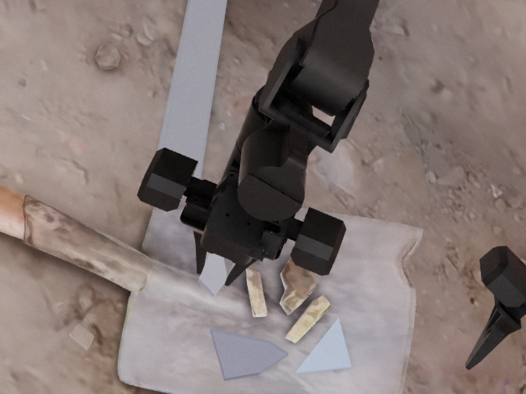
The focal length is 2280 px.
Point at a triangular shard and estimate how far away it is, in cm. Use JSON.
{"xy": [334, 341], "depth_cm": 214.9}
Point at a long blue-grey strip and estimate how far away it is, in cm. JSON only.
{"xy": [188, 136], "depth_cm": 225.9}
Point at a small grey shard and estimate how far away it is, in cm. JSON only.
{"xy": [242, 357], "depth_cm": 212.0}
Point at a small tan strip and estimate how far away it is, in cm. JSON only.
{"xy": [254, 301], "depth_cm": 214.6}
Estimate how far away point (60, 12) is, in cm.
225.4
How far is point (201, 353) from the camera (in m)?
2.122
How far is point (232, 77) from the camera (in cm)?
232.8
